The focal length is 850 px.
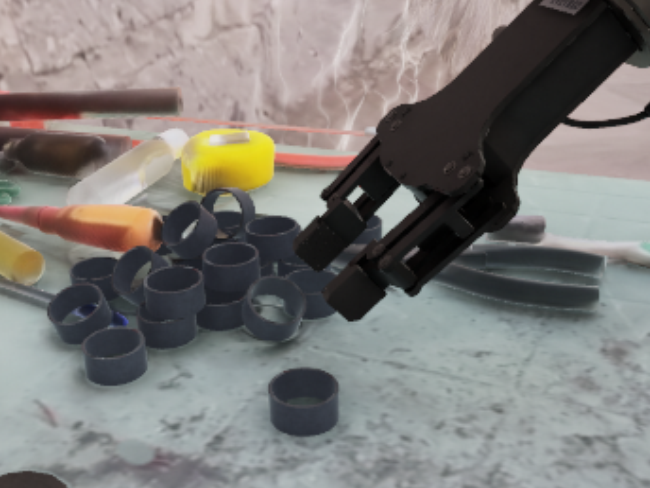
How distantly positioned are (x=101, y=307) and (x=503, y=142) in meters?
0.206

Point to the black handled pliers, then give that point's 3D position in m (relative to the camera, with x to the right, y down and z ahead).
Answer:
[545, 292], at (0.107, 0.024, 0.432)

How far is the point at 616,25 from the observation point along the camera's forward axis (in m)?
0.329

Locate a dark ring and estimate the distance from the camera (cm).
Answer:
[61, 301], 42.5 cm

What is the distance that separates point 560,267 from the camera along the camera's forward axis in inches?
18.57

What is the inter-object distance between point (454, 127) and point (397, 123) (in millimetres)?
40

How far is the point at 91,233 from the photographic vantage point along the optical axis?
0.477 m

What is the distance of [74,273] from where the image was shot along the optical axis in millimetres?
463

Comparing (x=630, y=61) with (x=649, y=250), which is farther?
(x=649, y=250)

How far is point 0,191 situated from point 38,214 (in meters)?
0.105

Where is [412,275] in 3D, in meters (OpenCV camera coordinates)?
(0.033, 0.012, 0.327)

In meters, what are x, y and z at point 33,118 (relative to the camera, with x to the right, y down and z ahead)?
(-0.243, -0.105, 0.691)

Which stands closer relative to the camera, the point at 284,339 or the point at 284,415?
the point at 284,415

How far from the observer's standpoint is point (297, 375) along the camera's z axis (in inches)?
14.42

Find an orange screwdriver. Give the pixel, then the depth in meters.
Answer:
(138, 222), 0.460 meters

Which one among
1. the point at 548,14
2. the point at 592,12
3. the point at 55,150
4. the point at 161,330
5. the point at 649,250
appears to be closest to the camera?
the point at 592,12

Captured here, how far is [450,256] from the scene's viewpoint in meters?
0.324

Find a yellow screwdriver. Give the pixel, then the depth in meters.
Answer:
[17,256], 0.462 meters

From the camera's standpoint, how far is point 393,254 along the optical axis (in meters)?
0.321

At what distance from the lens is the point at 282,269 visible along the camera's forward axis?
1.518 feet

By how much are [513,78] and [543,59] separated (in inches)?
0.50
